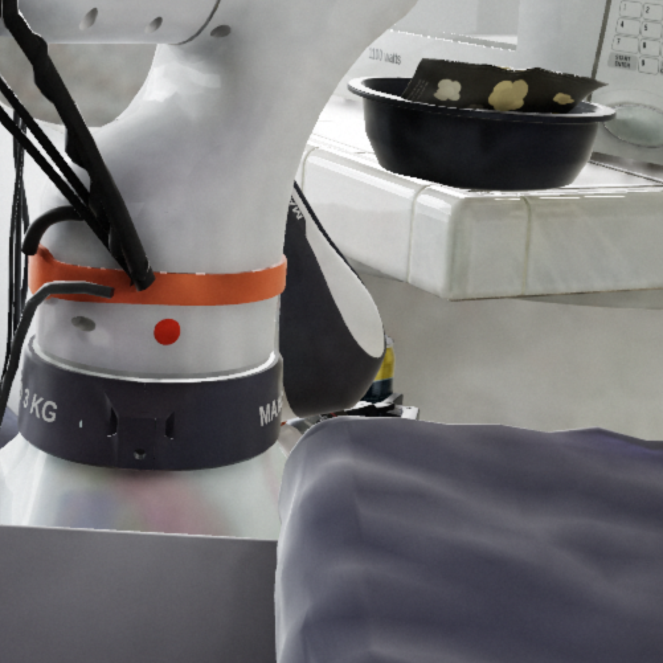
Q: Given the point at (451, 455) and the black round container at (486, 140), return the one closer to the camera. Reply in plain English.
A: It's the point at (451, 455).
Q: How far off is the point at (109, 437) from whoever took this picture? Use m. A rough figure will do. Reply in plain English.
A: I'd say 0.84 metres.
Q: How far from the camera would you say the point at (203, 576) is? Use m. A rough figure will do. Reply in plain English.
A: About 0.71 metres from the camera.
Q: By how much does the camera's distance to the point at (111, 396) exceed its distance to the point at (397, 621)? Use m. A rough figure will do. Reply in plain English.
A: Around 0.28 metres, I think.
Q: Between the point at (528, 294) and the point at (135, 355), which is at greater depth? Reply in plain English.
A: The point at (528, 294) is further.
